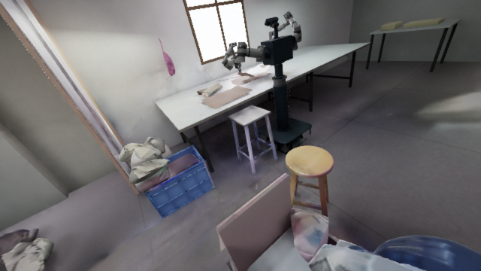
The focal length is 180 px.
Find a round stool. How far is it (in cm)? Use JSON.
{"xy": [307, 159], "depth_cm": 121.0}
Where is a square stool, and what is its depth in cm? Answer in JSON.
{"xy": [252, 114], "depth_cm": 184.6}
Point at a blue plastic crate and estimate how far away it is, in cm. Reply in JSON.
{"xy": [189, 188], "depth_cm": 179.4}
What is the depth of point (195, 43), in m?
2.579
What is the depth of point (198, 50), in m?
2.627
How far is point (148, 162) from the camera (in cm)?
157.2
